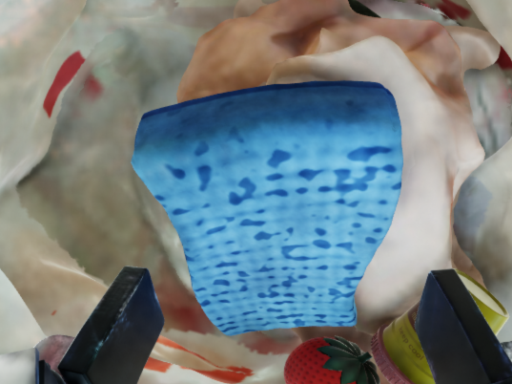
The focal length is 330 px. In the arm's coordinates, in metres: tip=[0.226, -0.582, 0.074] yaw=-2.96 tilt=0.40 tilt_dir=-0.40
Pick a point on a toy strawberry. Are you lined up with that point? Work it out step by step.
Toy strawberry: pixel (346, 376)
Going straight down, the gripper lands at: (307, 262)
Gap right in the image ≈ 0.014 m
Gap up in the image ≈ -0.062 m
Image right, in the arm's axes = (cos(yaw), sin(yaw)) = (cos(-2.96), sin(-2.96)) = (-0.984, -0.181)
Image up, in the arm's axes = (-sin(yaw), cos(yaw)) = (0.181, -0.984)
Move = gap right · image right + gap up · image up = 0.014 · (-0.984, -0.181) + (-0.062) · (0.181, -0.984) = (-0.025, 0.058) m
New position = tip + move = (0.226, -0.582) + (-0.025, 0.058) = (0.201, -0.524) m
Distance to move = √((-0.025)² + 0.058²) = 0.063 m
Lined up (within 0.02 m)? 0.063 ≥ 0.02, so no
